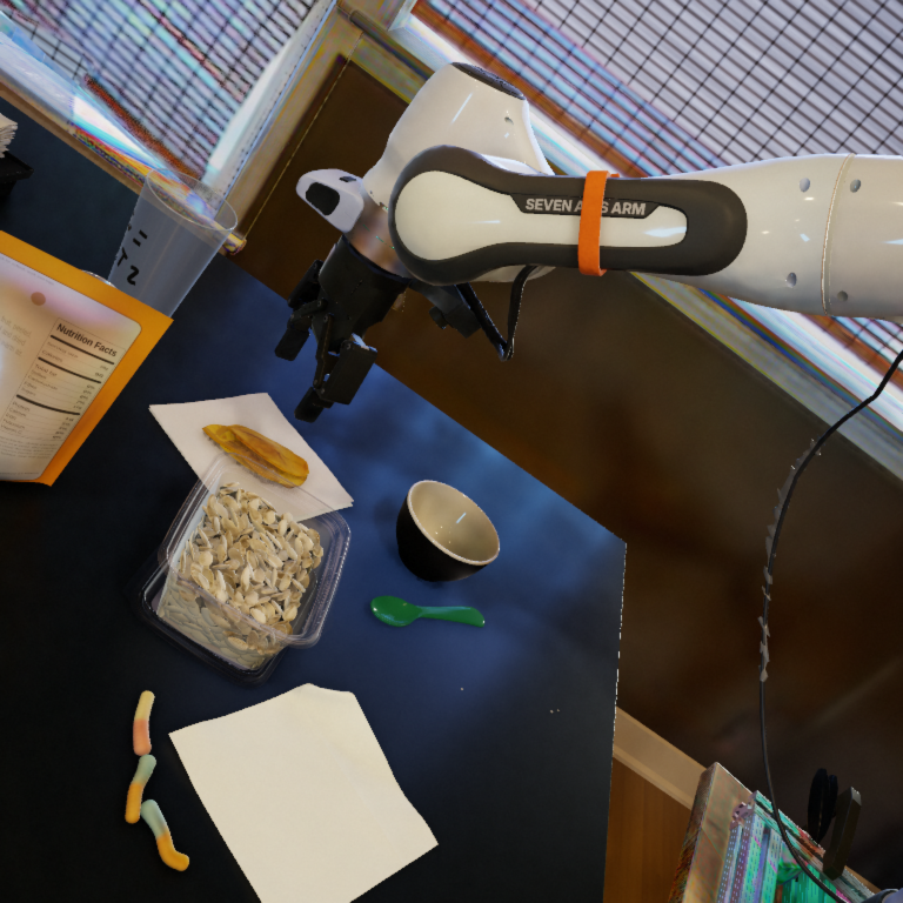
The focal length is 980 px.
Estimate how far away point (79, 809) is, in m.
0.628
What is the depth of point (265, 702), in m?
0.778
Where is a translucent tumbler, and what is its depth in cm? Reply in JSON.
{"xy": [166, 212], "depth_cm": 90.2}
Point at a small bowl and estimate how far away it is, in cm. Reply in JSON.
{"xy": [445, 524], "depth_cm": 107.0}
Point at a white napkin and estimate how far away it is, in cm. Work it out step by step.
Position in the image: (299, 791)
Edge pixels: (253, 705), (360, 894)
Apparent span = √((360 − 253)² + (894 − 705)²) = 217 px
Real span ≈ 16.2 cm
Depth = focal length × real span ÷ apparent span = 980 × 16.2 ÷ 217 = 73.2 cm
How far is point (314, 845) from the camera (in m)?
0.708
